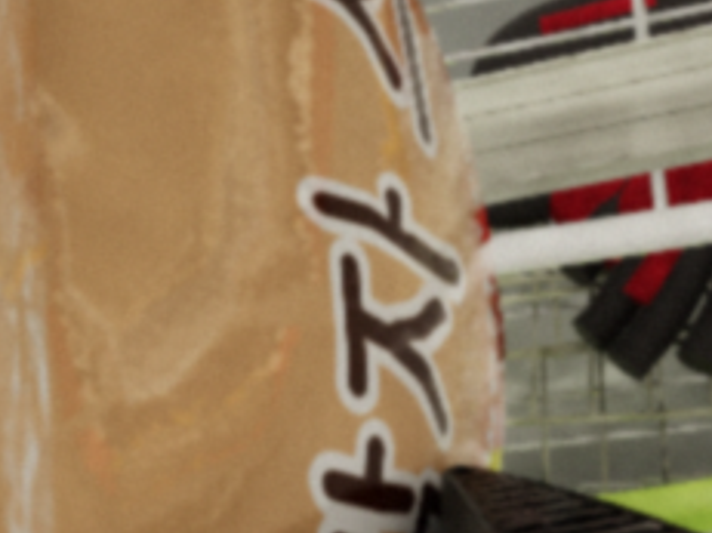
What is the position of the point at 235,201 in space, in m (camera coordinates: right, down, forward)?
(-0.013, -0.007, 0.167)

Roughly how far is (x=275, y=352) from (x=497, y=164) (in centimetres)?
32.2

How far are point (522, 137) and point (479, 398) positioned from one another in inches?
11.38

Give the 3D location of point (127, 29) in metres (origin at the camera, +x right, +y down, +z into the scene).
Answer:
(-0.025, -0.026, 0.168)

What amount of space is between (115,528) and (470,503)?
45 millimetres

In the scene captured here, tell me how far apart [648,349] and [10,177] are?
571 millimetres

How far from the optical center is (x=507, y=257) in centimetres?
46.8

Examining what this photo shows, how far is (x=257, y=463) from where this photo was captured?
15.6 centimetres

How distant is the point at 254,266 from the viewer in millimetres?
165

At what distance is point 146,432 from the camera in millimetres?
148

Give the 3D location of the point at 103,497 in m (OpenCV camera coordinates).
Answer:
(-0.024, 0.022, 0.141)

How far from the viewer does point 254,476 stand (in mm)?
155

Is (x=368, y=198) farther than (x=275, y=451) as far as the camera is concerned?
Yes

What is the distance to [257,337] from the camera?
0.528 feet

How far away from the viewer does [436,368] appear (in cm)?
18.5

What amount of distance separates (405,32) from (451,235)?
2.8cm

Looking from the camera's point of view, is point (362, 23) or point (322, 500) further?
point (362, 23)

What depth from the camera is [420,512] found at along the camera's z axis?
17.9 centimetres

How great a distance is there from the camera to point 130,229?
157 mm

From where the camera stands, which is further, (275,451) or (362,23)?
(362,23)

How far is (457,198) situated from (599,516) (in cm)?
5.4
